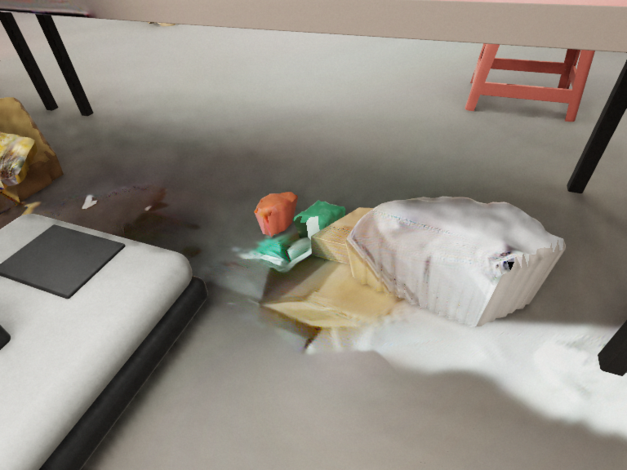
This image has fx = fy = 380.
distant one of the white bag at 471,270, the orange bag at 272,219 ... orange bag
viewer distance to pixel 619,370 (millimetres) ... 728
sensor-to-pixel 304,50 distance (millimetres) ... 2372
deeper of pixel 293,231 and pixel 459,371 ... pixel 293,231
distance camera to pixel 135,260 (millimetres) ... 755
